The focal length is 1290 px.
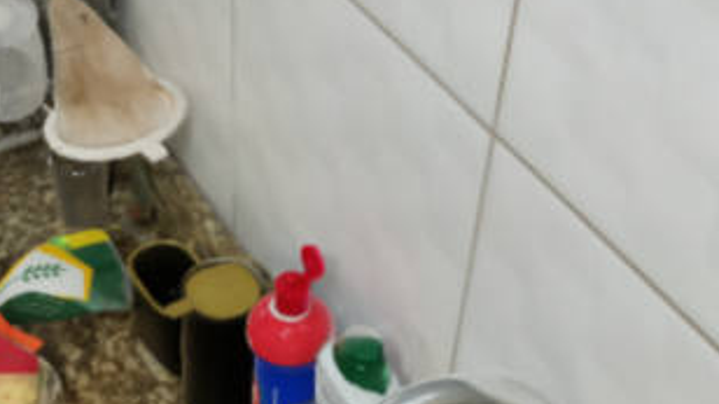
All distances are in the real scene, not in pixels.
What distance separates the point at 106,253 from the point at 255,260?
0.457 feet

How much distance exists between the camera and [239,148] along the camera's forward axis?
1.156 metres

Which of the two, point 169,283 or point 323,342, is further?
point 169,283

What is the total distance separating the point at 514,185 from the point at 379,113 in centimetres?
15.2

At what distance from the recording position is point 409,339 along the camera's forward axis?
0.988m

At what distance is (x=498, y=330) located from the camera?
0.866m

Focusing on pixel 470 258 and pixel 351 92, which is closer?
pixel 470 258

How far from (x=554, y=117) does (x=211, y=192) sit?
1.923ft

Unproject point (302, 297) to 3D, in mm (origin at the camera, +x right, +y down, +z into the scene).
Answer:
(-43, 71, 963)

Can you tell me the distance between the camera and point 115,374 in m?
1.208

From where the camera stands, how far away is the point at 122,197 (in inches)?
53.18

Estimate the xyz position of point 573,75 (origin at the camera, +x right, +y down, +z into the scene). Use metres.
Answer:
(0.116, -0.068, 0.703)

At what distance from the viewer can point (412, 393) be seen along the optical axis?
689 mm

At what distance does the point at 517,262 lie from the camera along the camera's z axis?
81.7 centimetres

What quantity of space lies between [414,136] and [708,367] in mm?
273

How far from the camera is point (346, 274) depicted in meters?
1.048

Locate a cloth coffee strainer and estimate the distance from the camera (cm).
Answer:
(94, 89), 113.8 cm

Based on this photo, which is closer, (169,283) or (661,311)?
(661,311)
